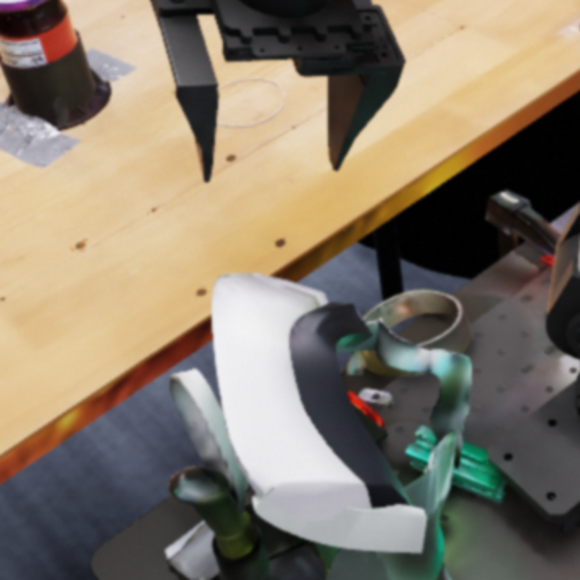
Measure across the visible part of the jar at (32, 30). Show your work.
Real size: about 5.5 cm
Endpoints: (28, 10), (41, 64)
Apparent size = sqrt((41 - 28)^2 + (64 - 10)^2) = 56 px
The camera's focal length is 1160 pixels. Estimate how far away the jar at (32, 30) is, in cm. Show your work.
Distance = focal length * real size / apparent size = 1160 * 5.5 / 56 = 113.9 cm
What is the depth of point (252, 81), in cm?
118.5
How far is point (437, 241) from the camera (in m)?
2.016
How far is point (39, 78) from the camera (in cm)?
111.2
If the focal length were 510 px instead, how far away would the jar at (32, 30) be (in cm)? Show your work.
Distance = focal length * real size / apparent size = 510 * 5.5 / 56 = 50.1 cm
